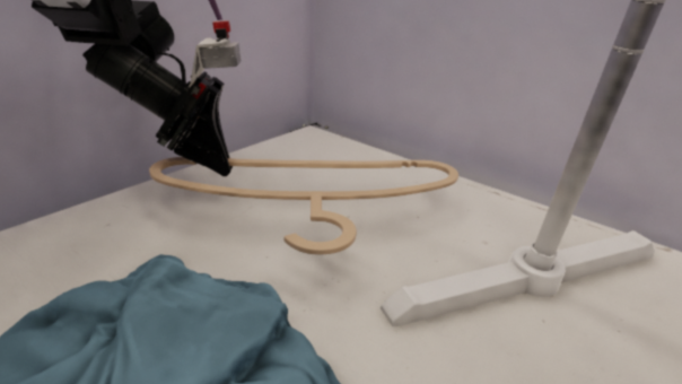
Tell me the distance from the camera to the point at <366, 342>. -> 410 millimetres
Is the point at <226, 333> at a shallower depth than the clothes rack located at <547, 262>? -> Yes
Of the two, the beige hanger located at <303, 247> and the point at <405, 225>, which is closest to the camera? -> The beige hanger located at <303, 247>
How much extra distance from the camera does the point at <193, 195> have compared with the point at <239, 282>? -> 198 millimetres
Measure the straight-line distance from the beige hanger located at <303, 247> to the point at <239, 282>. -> 80 millimetres
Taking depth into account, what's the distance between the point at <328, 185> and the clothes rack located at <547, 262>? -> 344 millimetres
